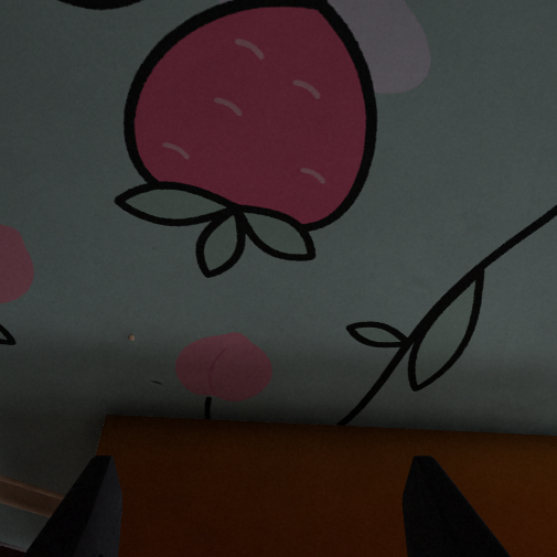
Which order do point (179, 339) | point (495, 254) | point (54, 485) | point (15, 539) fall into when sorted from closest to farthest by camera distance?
point (495, 254), point (179, 339), point (54, 485), point (15, 539)

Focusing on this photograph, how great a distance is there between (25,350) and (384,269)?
132 mm

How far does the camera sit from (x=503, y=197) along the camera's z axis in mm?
190

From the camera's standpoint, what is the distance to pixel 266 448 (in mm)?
242

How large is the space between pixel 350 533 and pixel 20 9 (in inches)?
7.31

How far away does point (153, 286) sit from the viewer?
210 mm

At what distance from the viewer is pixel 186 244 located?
20.0cm

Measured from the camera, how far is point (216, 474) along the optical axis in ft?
0.758

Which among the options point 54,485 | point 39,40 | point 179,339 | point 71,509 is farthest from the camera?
point 54,485

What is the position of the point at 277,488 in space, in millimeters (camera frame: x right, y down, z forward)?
(0, 76, 228)

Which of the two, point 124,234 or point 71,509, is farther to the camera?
point 124,234

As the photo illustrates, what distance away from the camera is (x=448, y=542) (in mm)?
88

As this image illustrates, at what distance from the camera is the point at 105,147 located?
17.8cm

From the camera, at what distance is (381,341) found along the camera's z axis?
226 millimetres

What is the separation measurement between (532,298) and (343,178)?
79 millimetres

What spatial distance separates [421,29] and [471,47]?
1.4 centimetres

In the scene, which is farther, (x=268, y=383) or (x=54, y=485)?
(x=54, y=485)

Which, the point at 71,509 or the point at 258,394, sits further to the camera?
the point at 258,394

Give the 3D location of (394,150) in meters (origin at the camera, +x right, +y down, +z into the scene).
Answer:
(0.032, -0.035, 0.180)

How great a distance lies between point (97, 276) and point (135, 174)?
42mm

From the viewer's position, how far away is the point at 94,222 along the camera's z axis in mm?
194

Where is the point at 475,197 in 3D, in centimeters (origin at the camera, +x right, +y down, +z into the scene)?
(5.8, -2.3, 19.0)

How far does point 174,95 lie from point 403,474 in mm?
157
